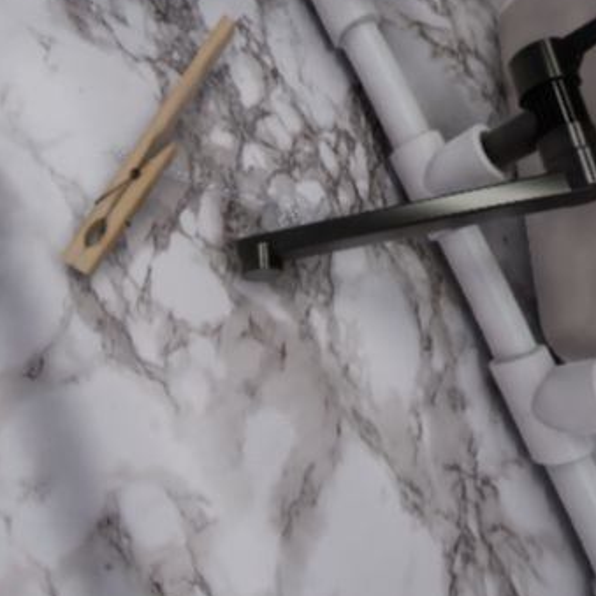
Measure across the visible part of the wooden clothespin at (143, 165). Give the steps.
Physical size ≈ 17.6 cm
Edges: (77, 268), (235, 25)
Size in pixels = √((235 - 77)² + (268 - 25)²) = 290 px
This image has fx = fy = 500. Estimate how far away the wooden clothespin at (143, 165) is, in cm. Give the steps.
Distance from the camera = focal length · physical size / size in pixels = 500 · 17.6 / 290 = 30.3 cm
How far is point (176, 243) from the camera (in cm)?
30.1
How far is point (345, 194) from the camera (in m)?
0.330
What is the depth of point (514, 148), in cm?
27.6
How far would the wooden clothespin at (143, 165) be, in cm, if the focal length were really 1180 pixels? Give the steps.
Distance from the camera = focal length · physical size / size in pixels = 1180 · 17.6 / 290 = 71.6 cm
